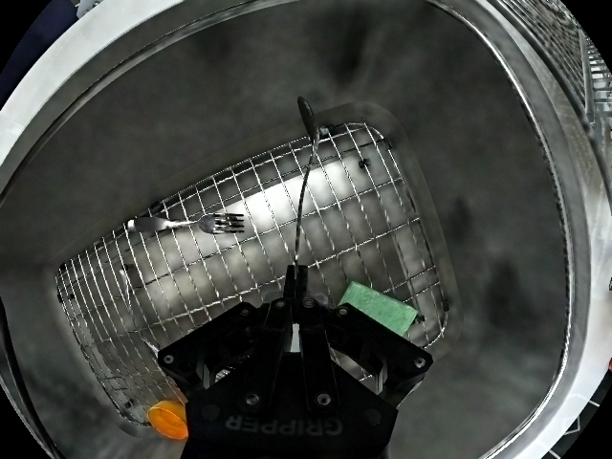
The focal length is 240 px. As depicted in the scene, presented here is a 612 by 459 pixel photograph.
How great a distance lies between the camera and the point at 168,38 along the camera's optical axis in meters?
0.09

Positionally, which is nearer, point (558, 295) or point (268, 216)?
point (558, 295)

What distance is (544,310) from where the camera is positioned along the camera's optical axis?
13.5 cm

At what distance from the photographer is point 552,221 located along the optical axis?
0.381 feet

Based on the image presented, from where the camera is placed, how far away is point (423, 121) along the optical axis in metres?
0.23

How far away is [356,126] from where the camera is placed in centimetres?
30.3

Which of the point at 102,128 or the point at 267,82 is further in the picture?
the point at 267,82

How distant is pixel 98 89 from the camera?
0.306ft

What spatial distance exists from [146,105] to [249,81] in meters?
0.09

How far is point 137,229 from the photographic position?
0.28 m

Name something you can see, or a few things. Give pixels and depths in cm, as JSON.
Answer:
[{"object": "metal spoon", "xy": [304, 108], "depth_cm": 18.4}, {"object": "small orange bowl", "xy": [177, 428], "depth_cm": 26.3}, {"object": "sink bottom grid", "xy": [62, 267], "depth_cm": 26.8}, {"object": "fork", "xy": [149, 224], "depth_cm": 27.5}]

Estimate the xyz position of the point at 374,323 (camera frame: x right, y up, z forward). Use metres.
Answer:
(0.034, -0.046, 0.107)

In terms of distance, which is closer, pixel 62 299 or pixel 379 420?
pixel 379 420

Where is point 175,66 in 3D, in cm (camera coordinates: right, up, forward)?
(-9.0, 11.2, 11.8)

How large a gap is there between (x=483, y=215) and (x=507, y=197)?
0.136 feet

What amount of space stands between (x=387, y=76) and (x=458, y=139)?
0.10m

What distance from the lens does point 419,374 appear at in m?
0.08

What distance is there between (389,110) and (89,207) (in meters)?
0.41
